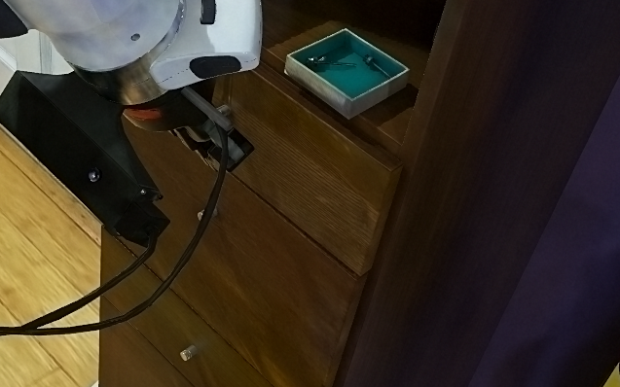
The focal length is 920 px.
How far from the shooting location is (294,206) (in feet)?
2.612

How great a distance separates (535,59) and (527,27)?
6.3 cm

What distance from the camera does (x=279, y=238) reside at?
830 millimetres

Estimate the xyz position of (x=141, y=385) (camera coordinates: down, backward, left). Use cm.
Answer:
(24.9, -119.6, 21.8)

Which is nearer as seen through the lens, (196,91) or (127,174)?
(127,174)

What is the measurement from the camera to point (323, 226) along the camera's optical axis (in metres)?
0.779

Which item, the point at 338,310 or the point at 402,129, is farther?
the point at 338,310

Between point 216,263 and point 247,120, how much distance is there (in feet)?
0.654

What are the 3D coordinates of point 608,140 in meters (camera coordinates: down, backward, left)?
(-0.060, -1.038, -0.337)

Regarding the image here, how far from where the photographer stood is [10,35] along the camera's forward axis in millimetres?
542

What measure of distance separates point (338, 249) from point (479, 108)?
168mm

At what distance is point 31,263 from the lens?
1.961m

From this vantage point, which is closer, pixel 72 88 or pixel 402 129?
pixel 72 88

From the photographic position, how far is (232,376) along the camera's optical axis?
101.1 cm

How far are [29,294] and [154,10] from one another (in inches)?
58.23

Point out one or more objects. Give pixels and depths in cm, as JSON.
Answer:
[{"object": "teal box", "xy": [346, 46], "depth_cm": 77.3}]

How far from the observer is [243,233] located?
0.869 meters

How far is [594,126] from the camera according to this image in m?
1.030
